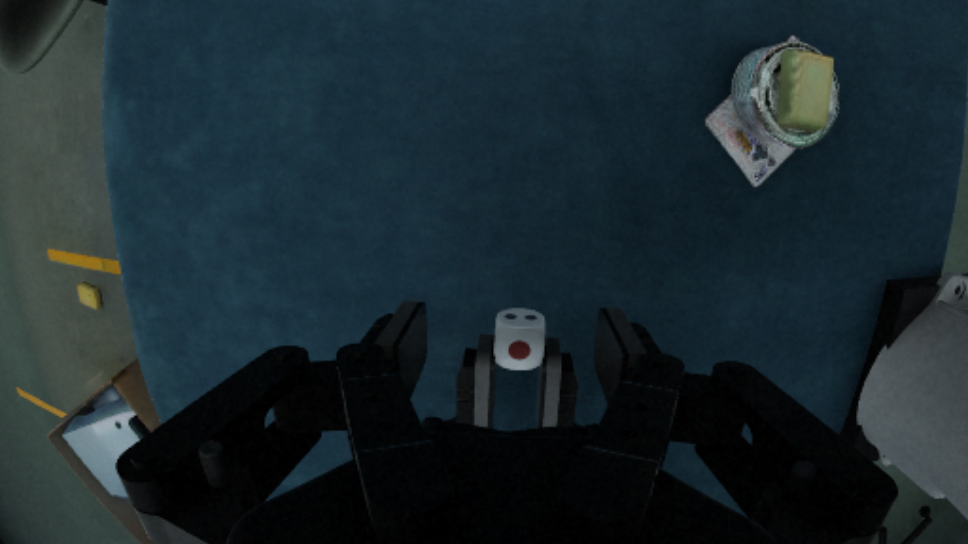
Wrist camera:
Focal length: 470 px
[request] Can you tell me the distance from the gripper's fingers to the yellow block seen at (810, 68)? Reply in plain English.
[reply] Looks like 19.6 centimeters.
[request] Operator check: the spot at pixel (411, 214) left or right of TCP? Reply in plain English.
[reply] Left!
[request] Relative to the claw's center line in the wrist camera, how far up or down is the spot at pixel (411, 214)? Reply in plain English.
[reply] A correction of 1.8 centimeters up.
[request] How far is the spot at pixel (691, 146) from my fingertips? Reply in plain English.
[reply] My estimate: 17.5 centimeters.
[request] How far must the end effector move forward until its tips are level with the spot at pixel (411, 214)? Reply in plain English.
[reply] Roughly 13.1 centimeters.
